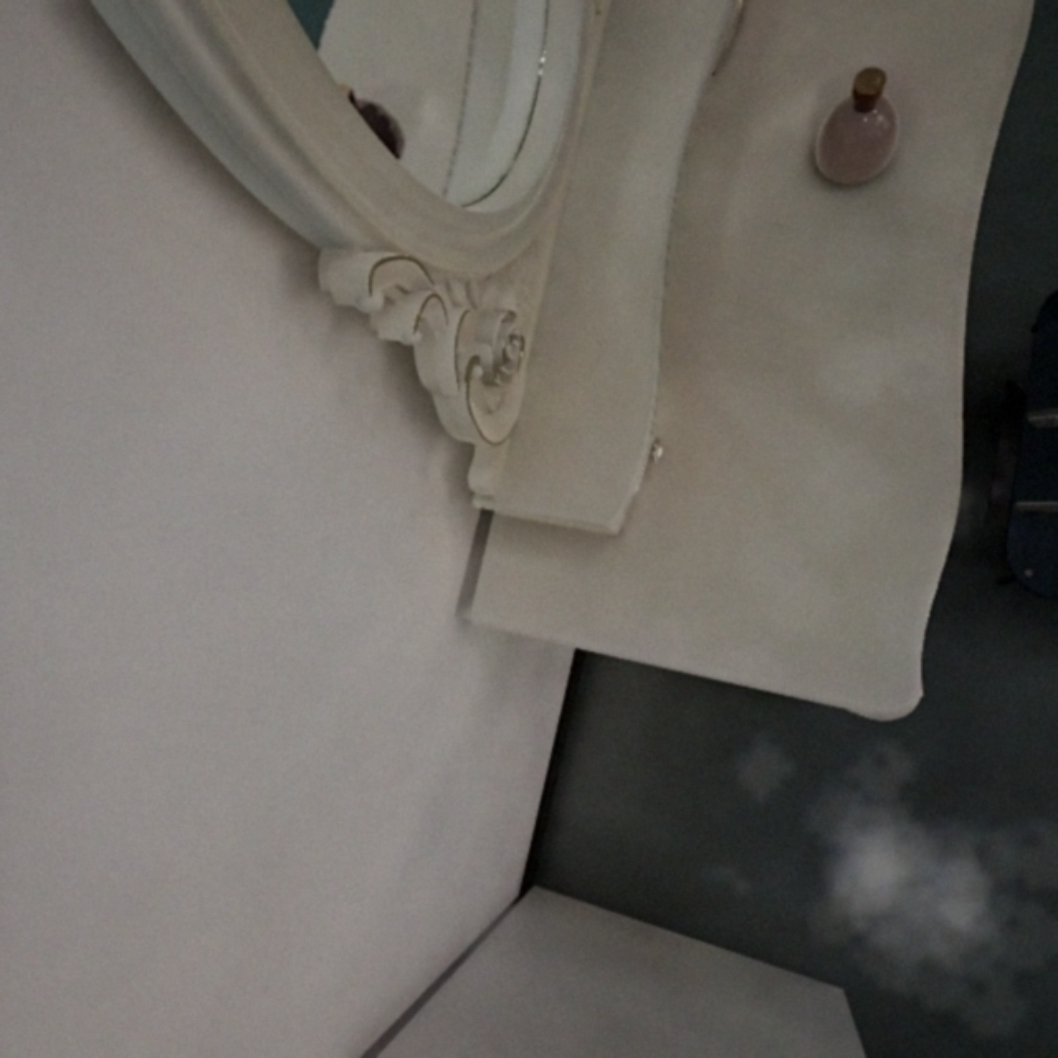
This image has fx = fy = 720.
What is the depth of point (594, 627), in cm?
77.0
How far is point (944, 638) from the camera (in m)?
1.338
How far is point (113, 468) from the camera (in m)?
0.368
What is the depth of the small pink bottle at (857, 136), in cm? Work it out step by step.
Actual size: about 7.9 cm
Endpoints: (857, 102), (857, 181)
Size in pixels = 181 - 102 = 79 px
Depth = focal length * actual size / size in pixels = 720 * 7.9 / 79 = 72.0 cm
